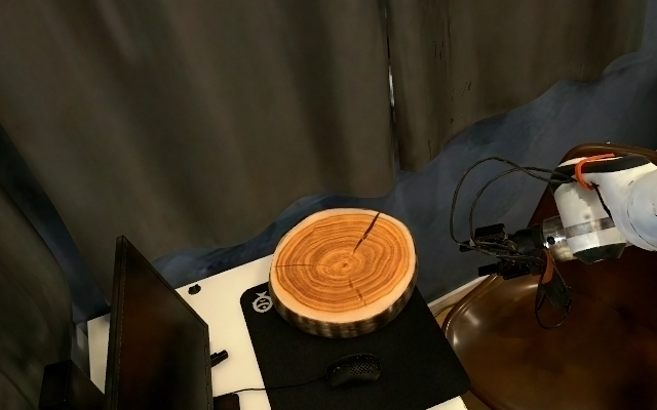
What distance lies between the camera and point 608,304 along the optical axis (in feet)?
5.293

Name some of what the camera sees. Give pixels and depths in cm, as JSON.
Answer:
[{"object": "black computer mouse", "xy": [365, 365], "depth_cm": 126.6}, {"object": "round wood-patterned disc", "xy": [343, 274], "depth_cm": 138.7}]

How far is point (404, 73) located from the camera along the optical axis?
1.293 metres

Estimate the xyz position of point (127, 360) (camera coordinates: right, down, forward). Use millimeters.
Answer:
(-315, 244, 943)

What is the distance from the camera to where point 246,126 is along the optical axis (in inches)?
50.53

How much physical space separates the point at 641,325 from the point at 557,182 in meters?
0.758

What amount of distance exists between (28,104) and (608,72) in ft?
5.198

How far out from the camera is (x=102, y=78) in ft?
3.590

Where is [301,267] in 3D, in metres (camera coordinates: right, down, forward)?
(-0.064, 0.147, 1.424)

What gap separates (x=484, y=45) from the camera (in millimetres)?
1395

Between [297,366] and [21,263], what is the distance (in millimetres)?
611

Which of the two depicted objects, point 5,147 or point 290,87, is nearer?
point 5,147

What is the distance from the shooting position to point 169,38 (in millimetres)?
1044

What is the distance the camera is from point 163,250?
56.07 inches

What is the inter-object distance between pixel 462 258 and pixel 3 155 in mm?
1473

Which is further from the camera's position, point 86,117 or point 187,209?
point 187,209

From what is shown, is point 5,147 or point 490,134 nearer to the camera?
point 5,147

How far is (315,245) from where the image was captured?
57.56 inches
